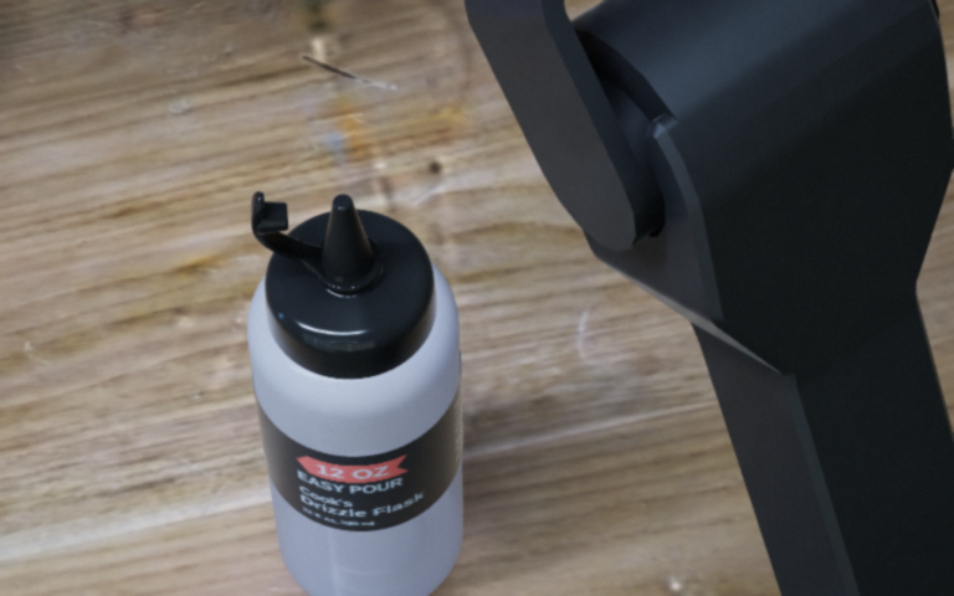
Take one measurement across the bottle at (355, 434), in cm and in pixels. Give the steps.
Physical size ≈ 6.0 cm
Edge pixels: (262, 442), (461, 426)
Apparent size = √((461 - 262)² + (442 - 426)²) = 200 px
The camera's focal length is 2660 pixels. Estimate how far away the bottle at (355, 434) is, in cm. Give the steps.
Depth = focal length × physical size / apparent size = 2660 × 6.0 / 200 = 79.8 cm
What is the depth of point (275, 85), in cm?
97.9
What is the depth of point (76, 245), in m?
0.94
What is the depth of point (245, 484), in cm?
89.1
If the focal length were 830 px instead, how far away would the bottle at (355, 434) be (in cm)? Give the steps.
Depth = focal length × physical size / apparent size = 830 × 6.0 / 200 = 24.9 cm
